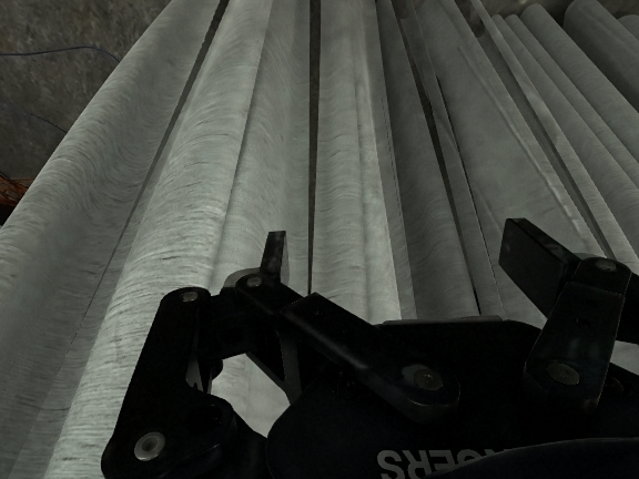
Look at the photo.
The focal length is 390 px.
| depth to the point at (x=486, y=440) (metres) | 0.069 |
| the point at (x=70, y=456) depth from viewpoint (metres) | 0.266 |
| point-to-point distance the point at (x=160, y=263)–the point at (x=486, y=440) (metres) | 0.329 |
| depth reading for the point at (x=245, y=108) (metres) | 0.484 |
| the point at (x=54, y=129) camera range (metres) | 1.532 |
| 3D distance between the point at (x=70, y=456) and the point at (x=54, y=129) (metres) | 1.683 |
